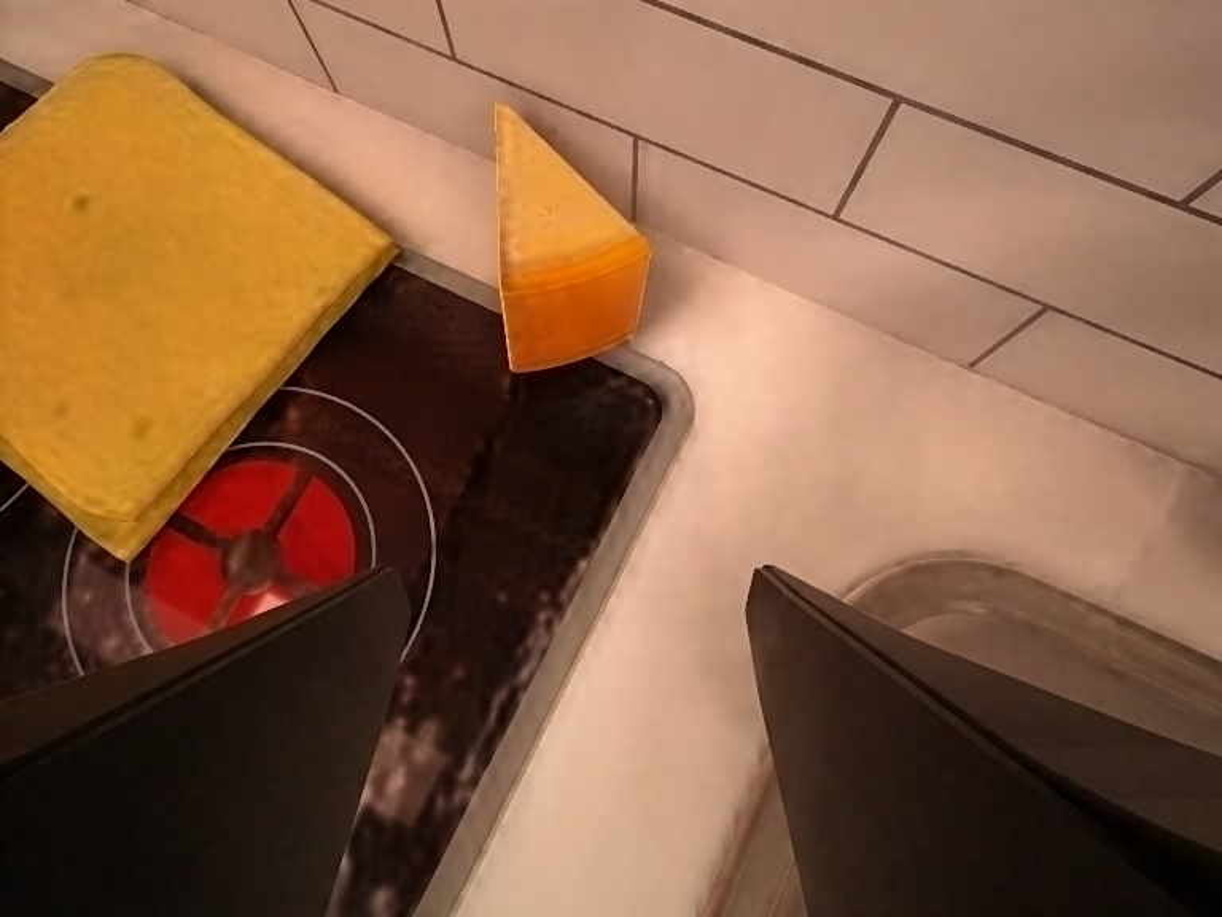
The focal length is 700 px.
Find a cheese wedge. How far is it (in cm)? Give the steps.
Location: (552, 225)
Edge pixels: (498, 236), (639, 233)
Size in the image = sqrt((639 - 498)**2 + (236 - 233)**2) = 141 px
True size ~ 3.1 cm
Distance from the camera = focal length * true size / size in the image = 700 * 3.1 / 141 = 15.4 cm
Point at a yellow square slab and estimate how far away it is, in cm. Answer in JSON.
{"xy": [221, 253], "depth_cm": 18.4}
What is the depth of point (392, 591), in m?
0.099
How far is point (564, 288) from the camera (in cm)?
15.1
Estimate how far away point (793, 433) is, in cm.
18.5
